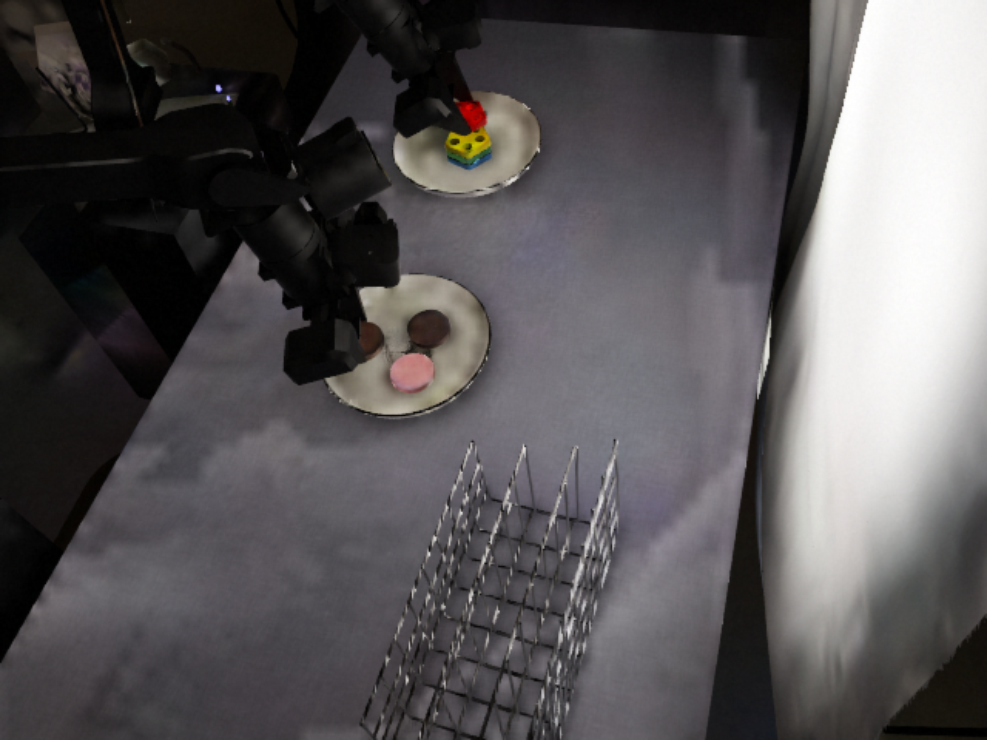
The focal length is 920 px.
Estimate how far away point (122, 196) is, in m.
0.670
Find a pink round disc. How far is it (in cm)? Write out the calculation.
Position in the image: (415, 378)
Edge pixels: (390, 373), (434, 373)
Apparent size = 434 - 390 = 44 px
True size ≈ 4.4 cm
Distance from the camera = focal length · true size / apparent size = 920 · 4.4 / 44 = 92.0 cm
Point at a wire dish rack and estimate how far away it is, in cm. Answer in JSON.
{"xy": [537, 714], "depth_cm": 58.1}
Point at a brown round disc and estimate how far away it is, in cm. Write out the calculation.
Position in the image: (427, 324)
Edge pixels: (407, 329), (451, 329)
Apparent size = 451 - 407 = 44 px
True size ≈ 4.7 cm
Distance from the camera = focal length · true size / apparent size = 920 · 4.7 / 44 = 98.3 cm
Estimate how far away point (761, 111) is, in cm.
110.6
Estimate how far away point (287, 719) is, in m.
0.750
